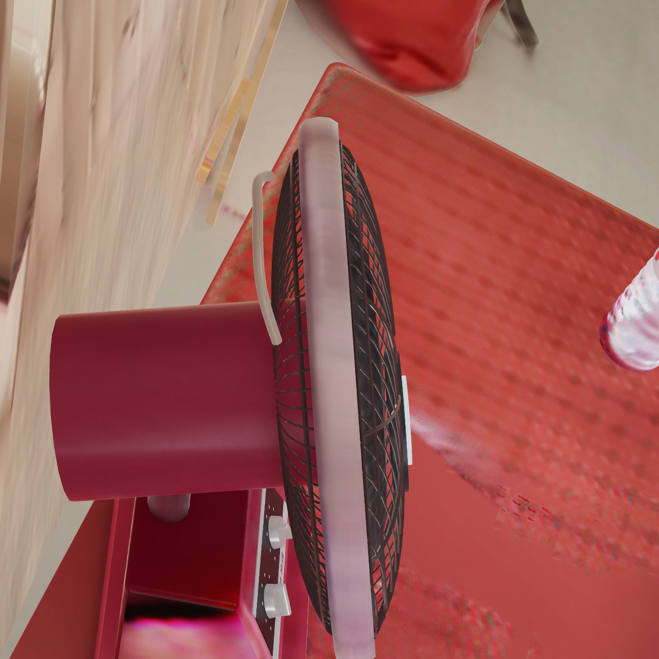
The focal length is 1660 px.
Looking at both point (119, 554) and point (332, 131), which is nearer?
point (332, 131)

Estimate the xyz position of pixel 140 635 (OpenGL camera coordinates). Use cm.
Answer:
(-11.4, -18.5, -100.3)

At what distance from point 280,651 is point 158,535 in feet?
0.421

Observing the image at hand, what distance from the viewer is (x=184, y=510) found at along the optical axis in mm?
1005

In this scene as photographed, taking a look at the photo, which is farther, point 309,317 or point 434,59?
point 434,59

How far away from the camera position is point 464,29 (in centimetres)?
248.9

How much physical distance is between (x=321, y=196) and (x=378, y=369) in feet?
0.290

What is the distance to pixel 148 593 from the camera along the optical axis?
3.205 feet

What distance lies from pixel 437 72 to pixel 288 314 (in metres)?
1.678

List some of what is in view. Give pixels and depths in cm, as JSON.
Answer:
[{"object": "red table fan", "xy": [273, 396], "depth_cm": 86.4}]

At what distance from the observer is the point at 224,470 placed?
88.1 cm

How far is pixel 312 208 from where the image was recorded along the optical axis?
799 mm

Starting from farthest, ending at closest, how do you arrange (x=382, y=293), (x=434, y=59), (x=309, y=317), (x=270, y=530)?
(x=434, y=59), (x=270, y=530), (x=382, y=293), (x=309, y=317)

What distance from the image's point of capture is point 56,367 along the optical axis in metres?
0.872

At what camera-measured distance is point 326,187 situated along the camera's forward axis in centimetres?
80.7

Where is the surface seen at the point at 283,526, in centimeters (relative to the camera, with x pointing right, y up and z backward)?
(-2.9, -12.7, -106.9)

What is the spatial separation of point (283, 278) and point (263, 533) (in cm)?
18.4

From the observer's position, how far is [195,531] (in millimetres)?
1011
